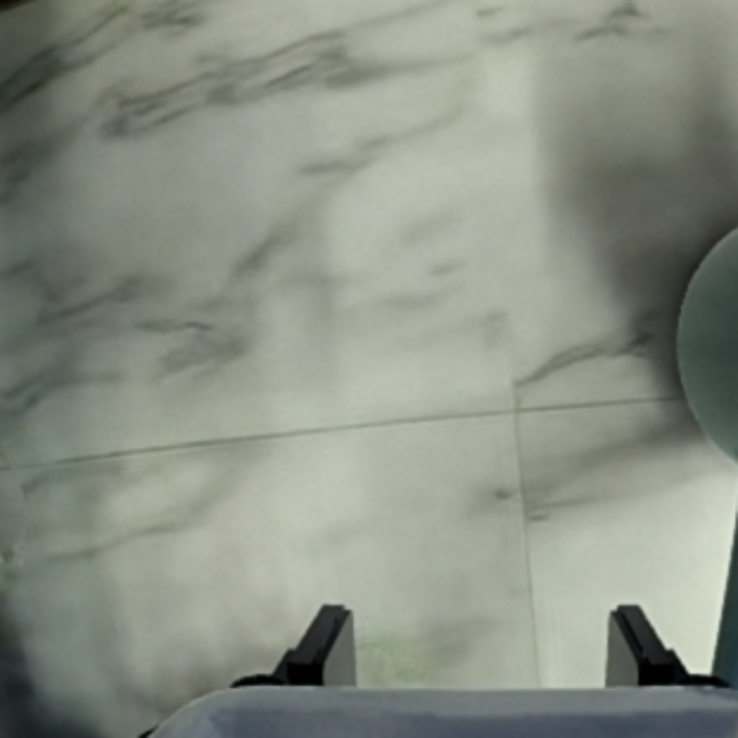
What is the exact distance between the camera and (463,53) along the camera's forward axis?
0.366 m

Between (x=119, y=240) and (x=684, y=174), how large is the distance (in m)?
0.293

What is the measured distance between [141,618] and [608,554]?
0.257 meters

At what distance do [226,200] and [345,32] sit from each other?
10.7 cm

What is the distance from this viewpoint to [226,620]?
38.9 cm

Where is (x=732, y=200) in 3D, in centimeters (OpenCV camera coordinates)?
(17.9, -9.1, 34.7)

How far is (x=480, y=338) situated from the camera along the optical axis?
1.203ft

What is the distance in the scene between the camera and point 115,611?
0.399 m

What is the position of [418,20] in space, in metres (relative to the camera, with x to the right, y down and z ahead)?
(0.020, -0.183, 0.369)

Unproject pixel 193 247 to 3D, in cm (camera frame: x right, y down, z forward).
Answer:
(-9.2, -6.4, 38.8)

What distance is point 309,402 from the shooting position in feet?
1.246

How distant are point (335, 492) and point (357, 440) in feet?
0.094

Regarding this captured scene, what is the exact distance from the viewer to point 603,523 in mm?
359

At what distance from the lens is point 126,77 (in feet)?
1.290

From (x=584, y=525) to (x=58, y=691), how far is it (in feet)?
1.068

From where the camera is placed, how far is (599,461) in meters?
0.359

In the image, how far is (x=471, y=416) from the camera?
14.48 inches
